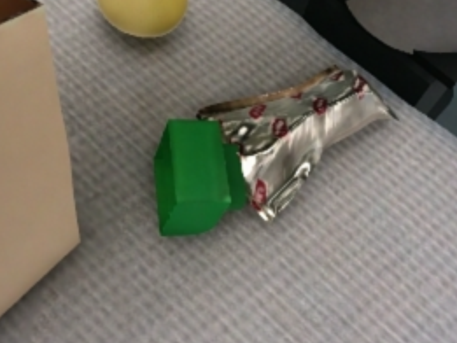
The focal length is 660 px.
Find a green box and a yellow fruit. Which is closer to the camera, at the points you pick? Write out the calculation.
Green box: pixel (202, 191), depth ≈ 43.5 cm
Yellow fruit: pixel (140, 6), depth ≈ 51.8 cm
Comparison: 43.5 < 51.8
Answer: green box
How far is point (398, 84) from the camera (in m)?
0.61
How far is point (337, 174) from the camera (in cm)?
52.3
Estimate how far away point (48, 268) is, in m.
0.45
